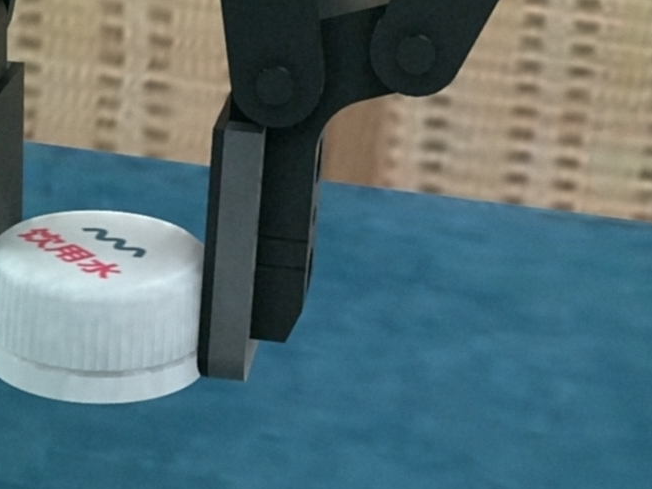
**Question:** I'm trying to tell which is farther from the camera, the spot at pixel (x=343, y=50) or the spot at pixel (x=329, y=354).
**Answer:** the spot at pixel (x=329, y=354)

**Question:** Where along the depth axis is the spot at pixel (x=158, y=452), counting from the camera? Use centimetres.
**Answer:** 61.2 centimeters

**Question:** what is distance between the spot at pixel (x=363, y=81) and the spot at pixel (x=553, y=337)
Use centimetres.
**Answer:** 38.5 centimeters

**Question:** So is the spot at pixel (x=553, y=337) further from the camera than 50 centimeters, would you say?
**Answer:** yes

**Question:** which is nearer, the spot at pixel (x=204, y=484) or the spot at pixel (x=363, y=81)
**Answer:** the spot at pixel (x=363, y=81)

